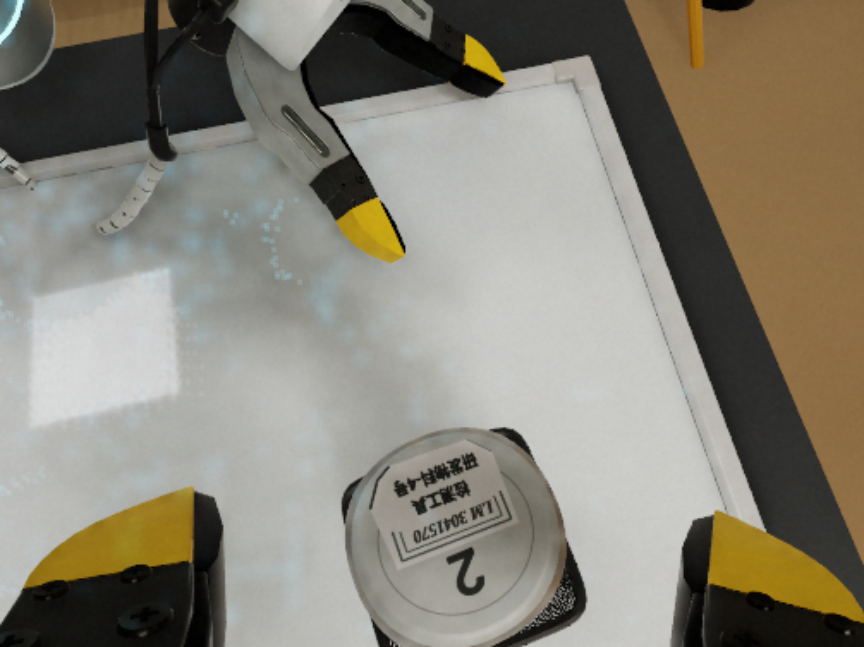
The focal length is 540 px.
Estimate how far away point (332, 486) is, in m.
0.33
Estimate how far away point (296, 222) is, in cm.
39.1
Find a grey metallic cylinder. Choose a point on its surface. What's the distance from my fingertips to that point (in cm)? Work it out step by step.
Where the fingertips would meet: at (455, 503), depth ≈ 13.0 cm
Grey metallic cylinder: at (445, 498), depth ≈ 12.3 cm
Forward = object depth − fingertip depth = 12.3 − 13.0 = -0.7 cm
Right of the fingertips ≈ -0.2 cm
Down from the fingertips ≈ -0.3 cm
Total distance = √(forward² + right² + down²) = √((-0.7)² + (-0.2)² + (-0.3)²) = 0.8 cm
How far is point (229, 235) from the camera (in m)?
0.39
